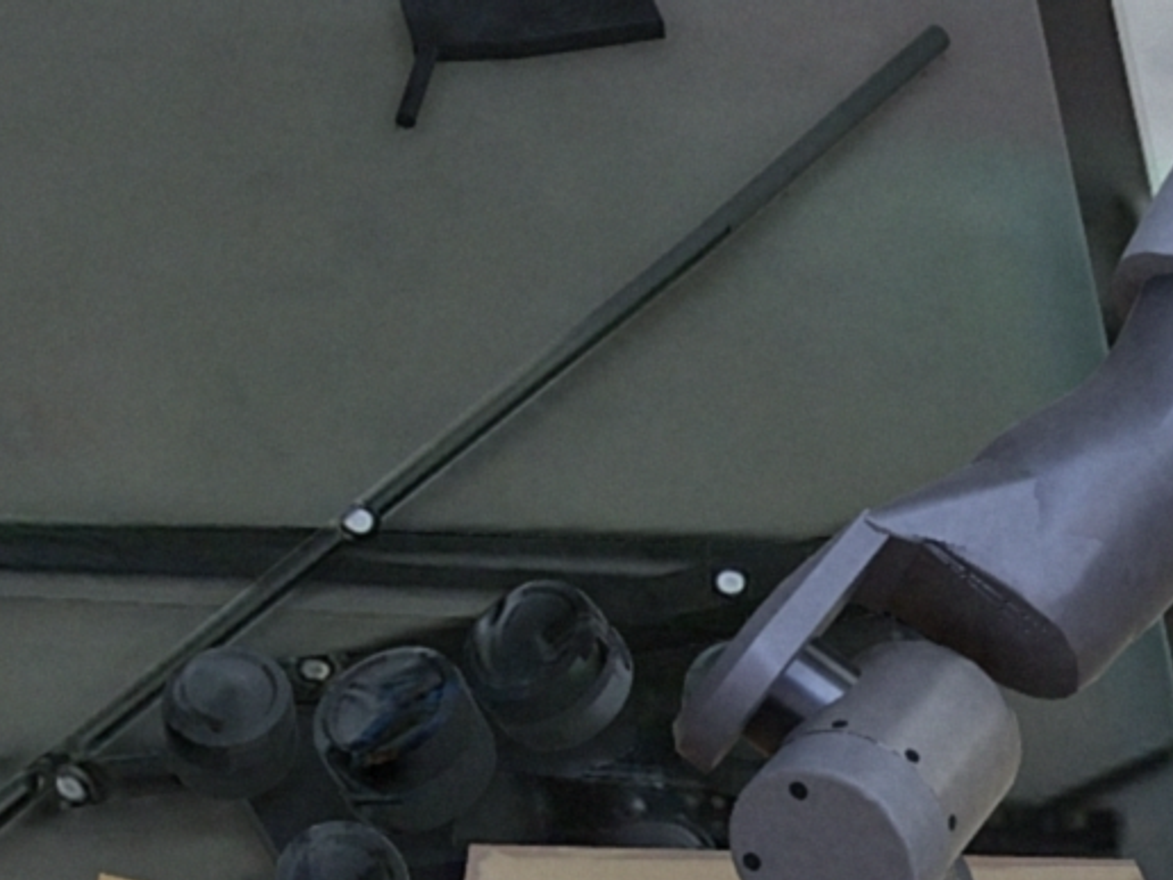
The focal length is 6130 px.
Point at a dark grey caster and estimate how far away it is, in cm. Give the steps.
Pixel: (221, 710)
Endpoints: (217, 648), (242, 800)
Size in pixels = sqrt((242 - 217)^2 + (800 - 648)^2) = 154 px
Real size ≈ 5.6 cm
Distance from the camera = focal length * real size / size in pixels = 6130 * 5.6 / 154 = 222.9 cm
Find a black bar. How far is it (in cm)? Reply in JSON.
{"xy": [694, 580], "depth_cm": 227.9}
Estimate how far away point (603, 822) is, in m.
2.198
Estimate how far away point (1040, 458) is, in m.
1.681
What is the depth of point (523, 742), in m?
2.222
